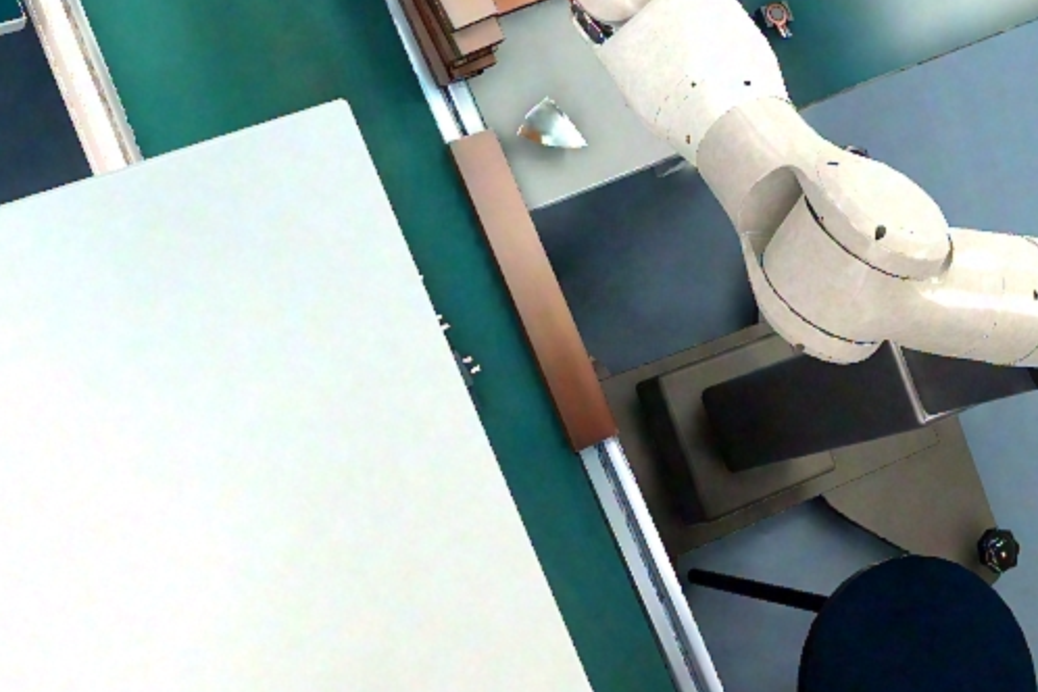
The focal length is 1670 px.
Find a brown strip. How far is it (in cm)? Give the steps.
Position in the image: (501, 234)
Edge pixels: (468, 135), (596, 443)
Apparent size = sqrt((596 - 468)^2 + (443 - 135)^2) = 334 px
Real size ≈ 30.5 cm
Depth = focal length * real size / apparent size = 1670 * 30.5 / 334 = 152.5 cm
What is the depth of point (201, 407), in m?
0.626
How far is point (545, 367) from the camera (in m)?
1.510
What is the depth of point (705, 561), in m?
2.341
